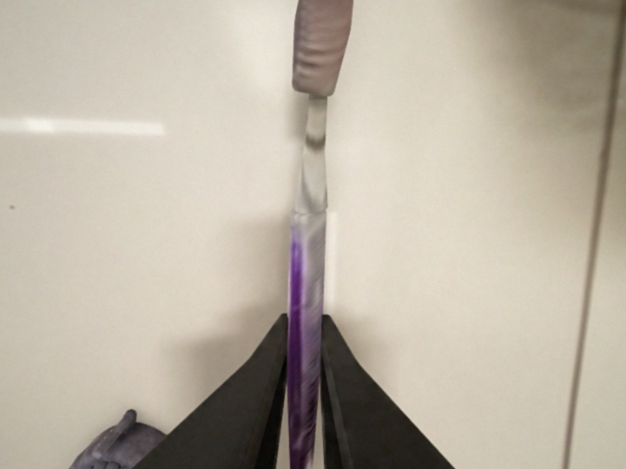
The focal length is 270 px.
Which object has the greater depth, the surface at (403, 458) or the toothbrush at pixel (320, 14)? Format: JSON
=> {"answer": "toothbrush at pixel (320, 14)"}
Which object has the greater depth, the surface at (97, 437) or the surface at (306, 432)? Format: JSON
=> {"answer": "surface at (97, 437)"}
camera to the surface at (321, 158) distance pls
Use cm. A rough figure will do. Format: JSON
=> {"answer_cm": 10}
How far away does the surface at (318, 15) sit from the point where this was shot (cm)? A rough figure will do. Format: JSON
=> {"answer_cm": 8}
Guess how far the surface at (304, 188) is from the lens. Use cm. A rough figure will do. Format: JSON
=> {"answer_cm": 9}
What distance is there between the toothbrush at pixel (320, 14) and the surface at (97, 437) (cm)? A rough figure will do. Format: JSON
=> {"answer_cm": 22}
